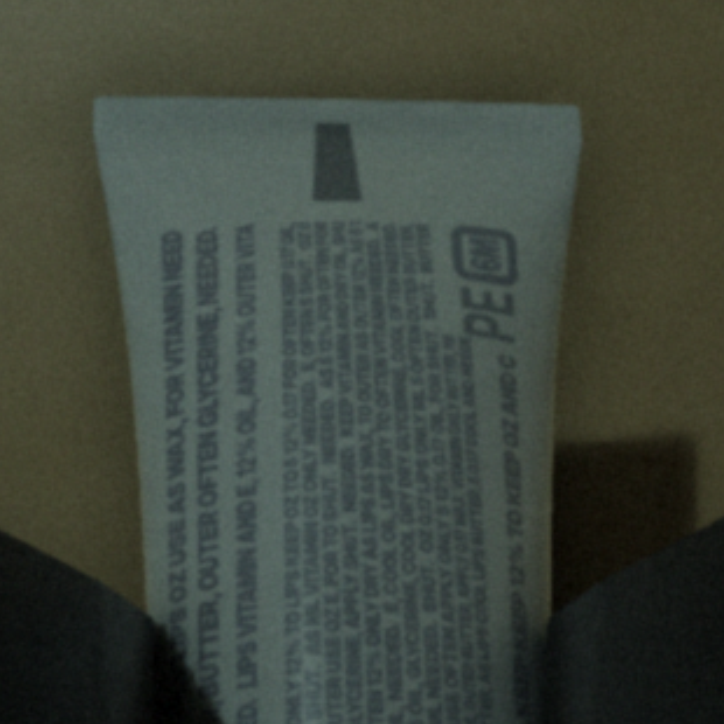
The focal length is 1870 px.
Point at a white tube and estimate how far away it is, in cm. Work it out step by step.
Pixel: (344, 433)
Edges: (138, 442), (553, 442)
Size in pixels = 553 - 138 = 415 px
Real size ≈ 1.9 cm
Depth = focal length * real size / size in pixels = 1870 * 1.9 / 415 = 8.6 cm
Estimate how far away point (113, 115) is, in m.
0.095
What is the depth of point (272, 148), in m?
0.094
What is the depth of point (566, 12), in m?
0.125
